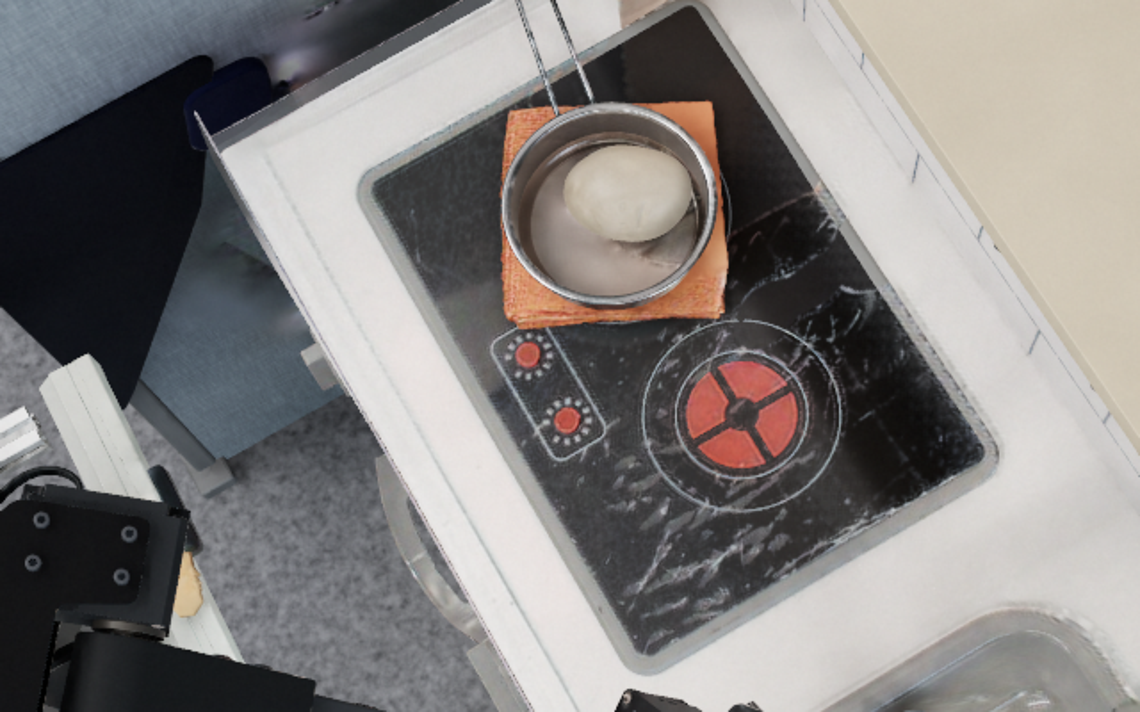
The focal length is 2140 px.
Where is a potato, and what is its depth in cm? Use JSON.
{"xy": [636, 189], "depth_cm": 97.2}
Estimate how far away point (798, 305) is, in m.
0.995
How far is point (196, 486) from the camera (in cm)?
164.7
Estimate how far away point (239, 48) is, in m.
1.136
